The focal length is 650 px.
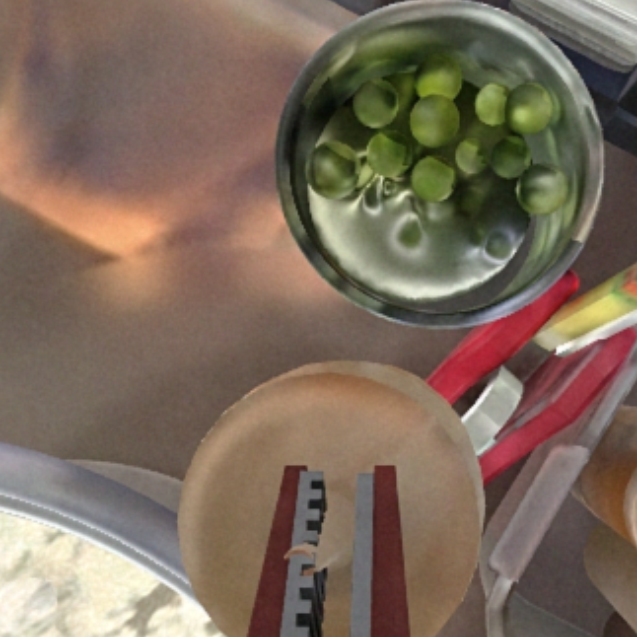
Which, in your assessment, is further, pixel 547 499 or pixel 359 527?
pixel 547 499

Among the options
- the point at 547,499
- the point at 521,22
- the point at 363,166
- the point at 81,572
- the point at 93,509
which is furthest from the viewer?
the point at 81,572

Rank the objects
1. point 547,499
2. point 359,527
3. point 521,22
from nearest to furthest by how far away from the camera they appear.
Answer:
point 359,527 < point 547,499 < point 521,22

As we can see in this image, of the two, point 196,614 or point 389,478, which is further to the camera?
point 196,614

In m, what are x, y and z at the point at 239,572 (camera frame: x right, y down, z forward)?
(-0.016, 0.051, 0.129)

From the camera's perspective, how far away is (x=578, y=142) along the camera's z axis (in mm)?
313

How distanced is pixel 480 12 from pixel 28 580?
1.248 ft

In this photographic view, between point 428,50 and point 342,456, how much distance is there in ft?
0.93

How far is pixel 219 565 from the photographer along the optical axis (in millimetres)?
131

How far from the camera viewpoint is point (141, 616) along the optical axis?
1.303 feet

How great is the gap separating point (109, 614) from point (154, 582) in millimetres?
30

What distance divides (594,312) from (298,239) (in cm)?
14.3

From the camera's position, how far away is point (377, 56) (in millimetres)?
344

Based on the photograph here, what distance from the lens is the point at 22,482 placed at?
252 mm

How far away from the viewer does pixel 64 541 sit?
394 millimetres

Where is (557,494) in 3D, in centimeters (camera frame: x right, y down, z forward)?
(11.1, 8.2, 28.6)

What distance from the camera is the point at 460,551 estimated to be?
0.12 meters

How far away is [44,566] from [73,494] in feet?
0.56

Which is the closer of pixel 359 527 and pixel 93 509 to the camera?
pixel 359 527

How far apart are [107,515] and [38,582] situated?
6.25 inches

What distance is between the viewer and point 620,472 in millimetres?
287

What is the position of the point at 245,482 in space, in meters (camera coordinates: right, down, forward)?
(-0.014, 0.033, 0.130)

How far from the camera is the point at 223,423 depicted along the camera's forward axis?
13.5 centimetres
